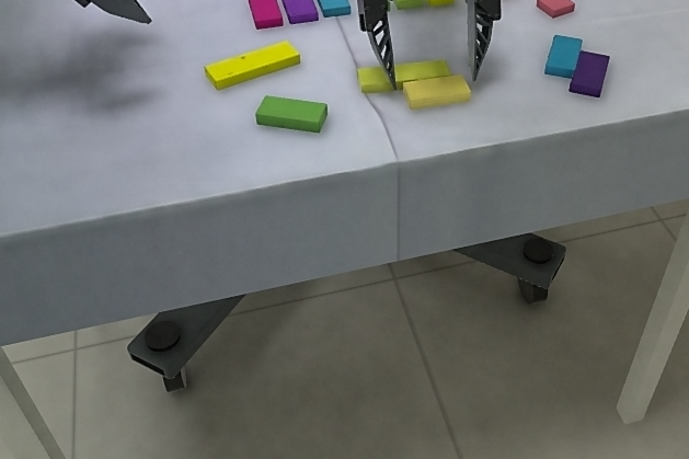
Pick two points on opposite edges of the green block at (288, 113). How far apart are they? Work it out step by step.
True size: about 6.3 cm
Endpoints: (257, 109), (326, 118)
Apparent size = sqrt((326 - 257)^2 + (118 - 109)^2) = 70 px
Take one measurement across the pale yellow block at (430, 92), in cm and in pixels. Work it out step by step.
True size: about 6.2 cm
Endpoints: (405, 96), (468, 87)
Apparent size = sqrt((468 - 405)^2 + (96 - 87)^2) = 64 px
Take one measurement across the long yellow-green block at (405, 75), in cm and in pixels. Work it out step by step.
True size: about 9.2 cm
Endpoints: (358, 81), (450, 71)
Apparent size = sqrt((450 - 358)^2 + (81 - 71)^2) = 93 px
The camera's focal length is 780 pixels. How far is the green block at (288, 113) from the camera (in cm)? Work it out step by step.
Depth = focal length * true size / apparent size = 780 * 6.3 / 70 = 70.2 cm
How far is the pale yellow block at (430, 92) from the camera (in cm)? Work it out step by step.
Depth = focal length * true size / apparent size = 780 * 6.2 / 64 = 75.6 cm
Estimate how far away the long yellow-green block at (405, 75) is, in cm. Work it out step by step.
Depth = focal length * true size / apparent size = 780 * 9.2 / 93 = 77.2 cm
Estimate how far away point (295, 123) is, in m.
0.708
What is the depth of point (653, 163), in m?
0.792
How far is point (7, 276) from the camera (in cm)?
63.7
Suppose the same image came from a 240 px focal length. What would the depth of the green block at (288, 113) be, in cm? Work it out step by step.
Depth = focal length * true size / apparent size = 240 * 6.3 / 70 = 21.6 cm
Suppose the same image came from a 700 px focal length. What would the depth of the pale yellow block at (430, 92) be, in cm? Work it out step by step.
Depth = focal length * true size / apparent size = 700 * 6.2 / 64 = 67.8 cm
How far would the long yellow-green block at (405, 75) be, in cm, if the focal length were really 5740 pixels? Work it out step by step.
Depth = focal length * true size / apparent size = 5740 * 9.2 / 93 = 567.8 cm
